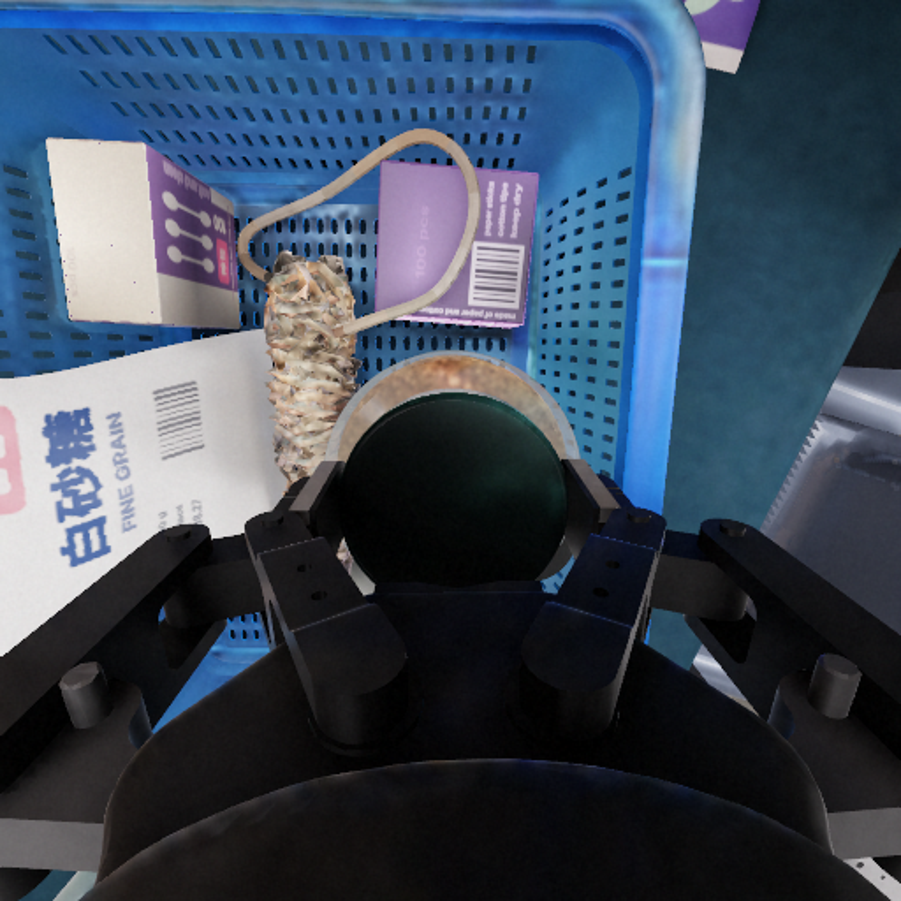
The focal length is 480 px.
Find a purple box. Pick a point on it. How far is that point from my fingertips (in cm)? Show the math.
Where the fingertips would meet: pixel (453, 488), depth ≈ 15.6 cm
Purple box: pixel (428, 222), depth ≈ 21.3 cm
Ahead = object depth - fingertip depth = 21.3 - 15.6 = 5.7 cm
Right of the fingertips ≈ -1.0 cm
Down from the fingertips ≈ -11.2 cm
Straight-line distance = √(ahead² + right² + down²) = √(5.7² + (-1.0)² + (-11.2)²) = 12.6 cm
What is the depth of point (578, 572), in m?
0.082
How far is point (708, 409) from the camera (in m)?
0.283
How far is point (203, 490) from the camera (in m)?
0.221
